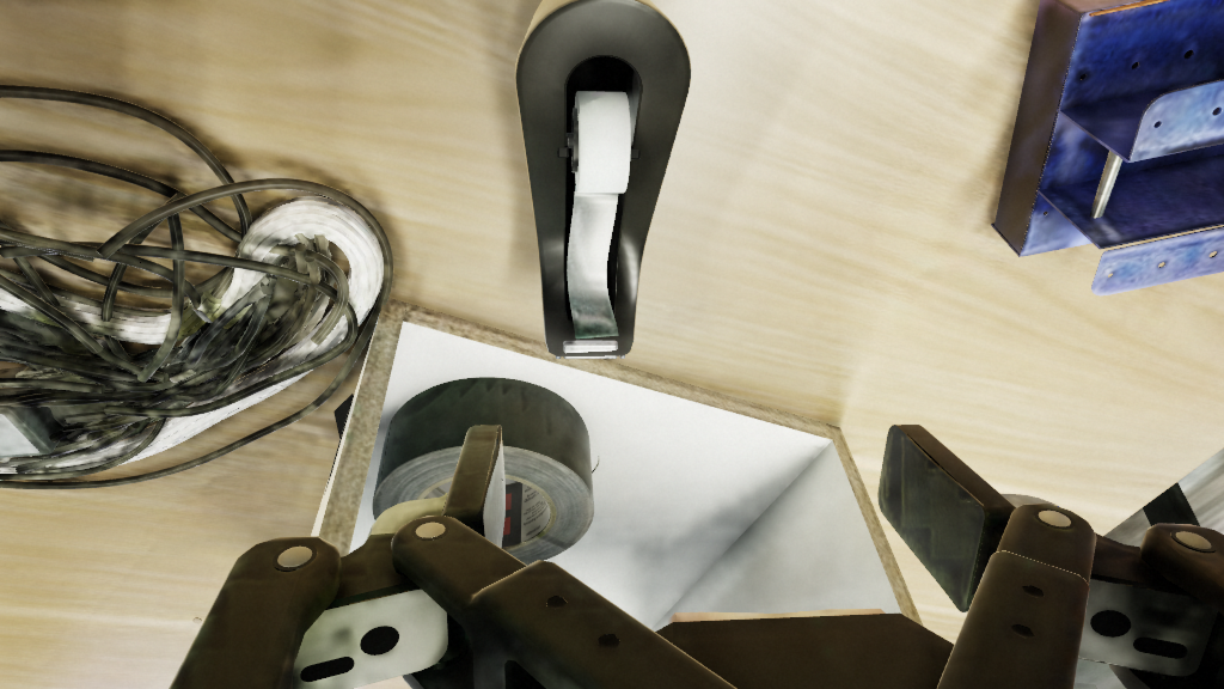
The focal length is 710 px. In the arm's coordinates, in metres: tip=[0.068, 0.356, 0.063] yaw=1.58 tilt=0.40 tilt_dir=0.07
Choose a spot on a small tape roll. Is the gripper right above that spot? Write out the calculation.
Small tape roll: at (610, 147)
Spot straight below the gripper: (629, 155)
Error right in the picture ≈ -0.009 m
Error up in the picture ≈ 0.007 m
Picture right, in the arm's axes = (cos(yaw), sin(yaw)) = (cos(1.58), sin(1.58)) = (-0.009, 1.000)
Picture up, in the arm's axes = (-sin(yaw), cos(yaw)) = (-1.000, -0.009)
Move = error right × picture right + error up × picture up = -0.009 × (-0.009, 1.000) + 0.007 × (-1.000, -0.009) = (-0.007, -0.009) m
Target = tip + move = (0.068, 0.356) + (-0.007, -0.009) = (0.061, 0.347) m
Distance to move = √((-0.007)² + (-0.009)²) = 0.011 m
Lined up (within 0.02 m)? 0.011 < 0.02, so yes
